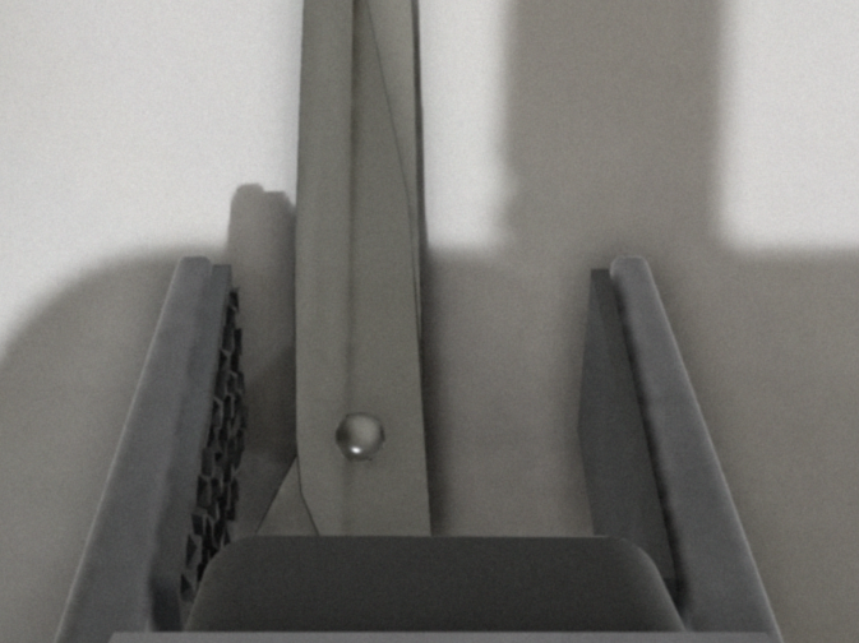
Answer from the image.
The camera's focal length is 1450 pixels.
How far should the end effector advance along its axis to be level with point column 506, row 129? In inches, please. A rough figure will do.
=> It's 1 inch.
Left or right: where is point column 506, row 129 relative to the jaws?
=> Looks like right.
